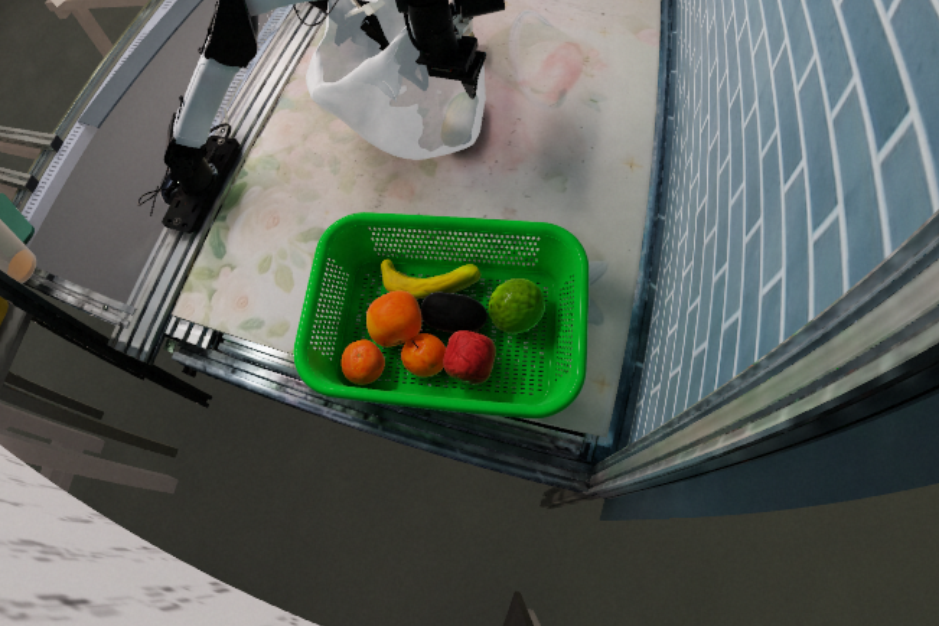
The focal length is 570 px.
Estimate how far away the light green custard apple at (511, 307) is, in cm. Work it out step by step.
True span ≈ 7.6 cm
Opposite edges: (491, 318), (542, 293)
Span in the image = sqrt((542 - 491)^2 + (318 - 293)^2) = 57 px
Distance from the camera = focal length * true span / span in the image = 570 * 7.6 / 57 = 76.0 cm
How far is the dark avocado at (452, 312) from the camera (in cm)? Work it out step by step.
True span ≈ 9.2 cm
Opposite edges: (421, 307), (487, 318)
Span in the image = sqrt((487 - 421)^2 + (318 - 307)^2) = 67 px
Distance from the camera = focal length * true span / span in the image = 570 * 9.2 / 67 = 78.3 cm
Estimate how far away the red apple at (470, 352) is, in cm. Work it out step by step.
True span ≈ 6.6 cm
Opposite edges: (463, 382), (475, 333)
Span in the image = sqrt((475 - 463)^2 + (382 - 333)^2) = 50 px
Distance from the camera = focal length * true span / span in the image = 570 * 6.6 / 50 = 75.2 cm
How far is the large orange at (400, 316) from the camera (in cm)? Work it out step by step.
True span ≈ 7.4 cm
Opposite edges: (368, 327), (419, 310)
Span in the image = sqrt((419 - 368)^2 + (327 - 310)^2) = 54 px
Distance from the camera = focal length * true span / span in the image = 570 * 7.4 / 54 = 78.1 cm
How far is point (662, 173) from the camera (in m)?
0.894
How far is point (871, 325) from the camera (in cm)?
15.3
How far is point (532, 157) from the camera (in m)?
0.924
